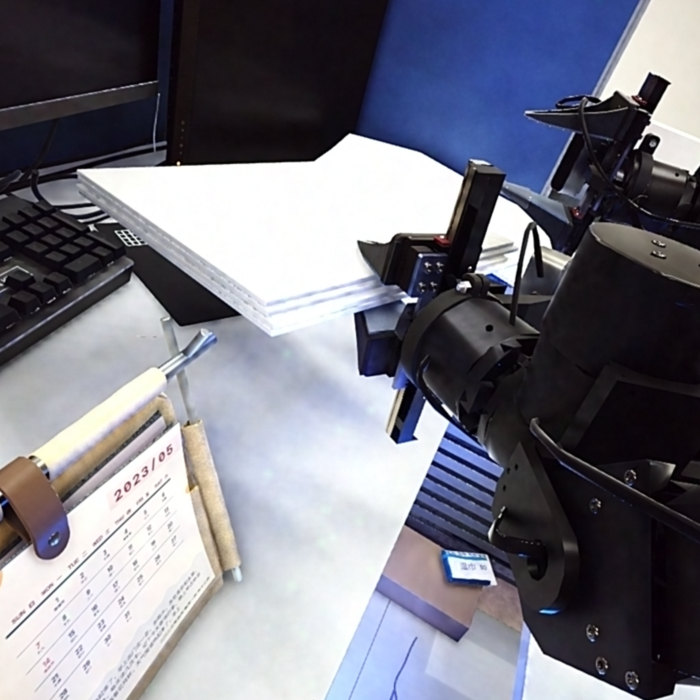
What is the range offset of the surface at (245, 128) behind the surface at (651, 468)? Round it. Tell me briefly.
The gap is 63 cm.
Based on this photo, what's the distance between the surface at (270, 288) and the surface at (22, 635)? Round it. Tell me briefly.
Approximately 18 cm.
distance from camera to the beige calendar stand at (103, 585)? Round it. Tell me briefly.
I'd estimate 25 cm.
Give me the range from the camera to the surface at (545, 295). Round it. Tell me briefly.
Depth: 34 cm.
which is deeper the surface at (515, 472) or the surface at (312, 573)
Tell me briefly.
That would be the surface at (312, 573).
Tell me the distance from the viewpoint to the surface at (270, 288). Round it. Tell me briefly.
Estimated at 28 cm.
